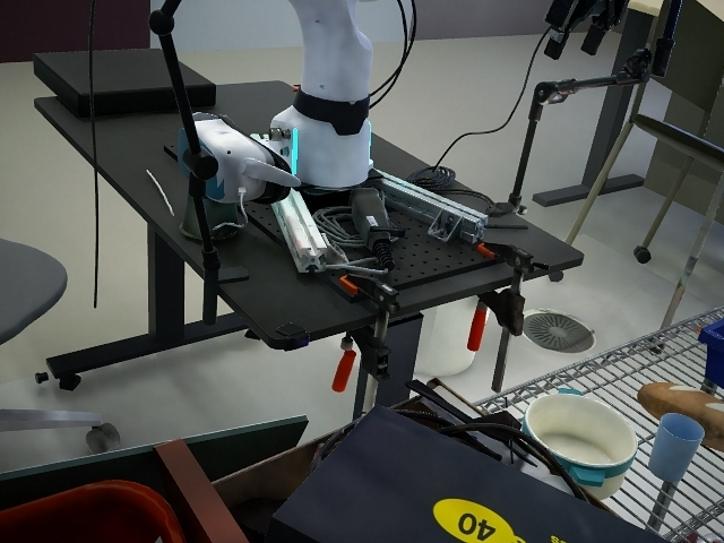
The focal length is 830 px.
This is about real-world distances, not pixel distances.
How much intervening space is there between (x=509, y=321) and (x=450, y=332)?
3.099 ft

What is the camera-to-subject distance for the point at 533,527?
51.4 cm

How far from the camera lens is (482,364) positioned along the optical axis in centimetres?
240.0

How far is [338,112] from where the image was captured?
4.262 ft

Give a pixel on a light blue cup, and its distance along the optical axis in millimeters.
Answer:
[673,466], 941 millimeters

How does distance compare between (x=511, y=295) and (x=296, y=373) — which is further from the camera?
(x=296, y=373)

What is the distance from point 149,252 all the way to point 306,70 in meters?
0.929

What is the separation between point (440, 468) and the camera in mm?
545

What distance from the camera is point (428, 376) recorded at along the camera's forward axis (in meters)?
2.317

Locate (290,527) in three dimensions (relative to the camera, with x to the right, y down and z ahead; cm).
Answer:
(-4.0, 14.2, 45.8)

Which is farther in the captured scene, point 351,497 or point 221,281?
point 221,281

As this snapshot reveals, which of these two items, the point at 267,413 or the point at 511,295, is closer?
the point at 511,295

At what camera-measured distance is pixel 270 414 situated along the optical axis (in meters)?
2.086

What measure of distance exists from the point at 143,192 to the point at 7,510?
923 mm

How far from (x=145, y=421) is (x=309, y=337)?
1.075 m

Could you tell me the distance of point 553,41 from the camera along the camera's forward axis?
110.3 centimetres

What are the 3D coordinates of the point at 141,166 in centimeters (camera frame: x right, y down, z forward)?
(-39.3, -18.7, 147.8)

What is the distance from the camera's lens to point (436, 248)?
1308 millimetres
